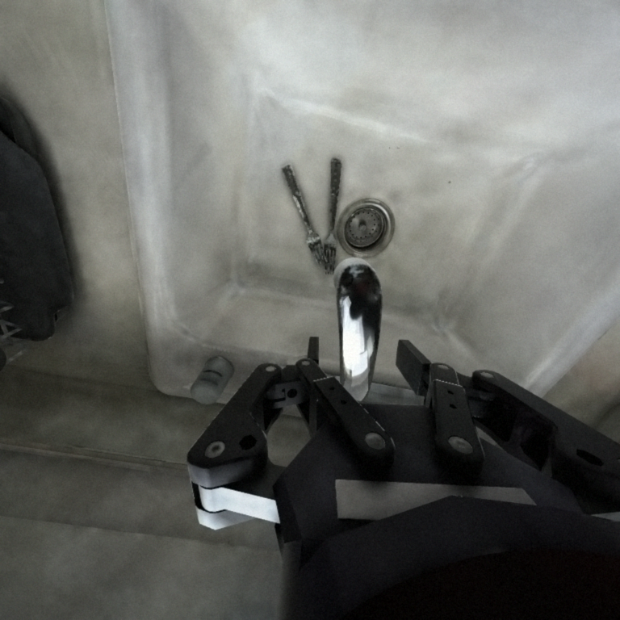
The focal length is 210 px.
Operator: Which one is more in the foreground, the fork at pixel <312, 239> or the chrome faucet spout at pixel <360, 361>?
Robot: the chrome faucet spout
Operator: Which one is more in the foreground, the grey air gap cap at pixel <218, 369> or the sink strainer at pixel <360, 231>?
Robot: the grey air gap cap
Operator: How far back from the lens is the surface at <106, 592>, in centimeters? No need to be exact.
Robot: 20 cm
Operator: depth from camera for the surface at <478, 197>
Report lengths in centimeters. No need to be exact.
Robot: 39 cm
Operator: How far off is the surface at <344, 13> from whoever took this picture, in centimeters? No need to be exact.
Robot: 21 cm
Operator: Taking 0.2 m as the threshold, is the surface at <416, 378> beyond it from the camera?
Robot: no
